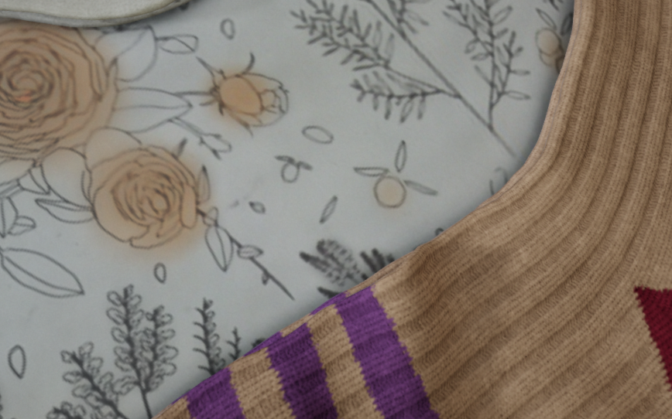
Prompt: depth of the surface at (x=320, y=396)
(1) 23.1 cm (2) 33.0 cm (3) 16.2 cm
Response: 3

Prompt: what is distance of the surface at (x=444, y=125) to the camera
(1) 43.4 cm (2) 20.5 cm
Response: 2

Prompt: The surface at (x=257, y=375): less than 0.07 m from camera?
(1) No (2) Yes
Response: 1

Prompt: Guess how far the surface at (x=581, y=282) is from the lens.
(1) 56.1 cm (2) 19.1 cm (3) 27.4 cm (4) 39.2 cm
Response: 2

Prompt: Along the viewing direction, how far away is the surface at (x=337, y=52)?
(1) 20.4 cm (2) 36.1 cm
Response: 1

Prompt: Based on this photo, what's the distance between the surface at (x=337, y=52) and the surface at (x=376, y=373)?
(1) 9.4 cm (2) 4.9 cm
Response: 1

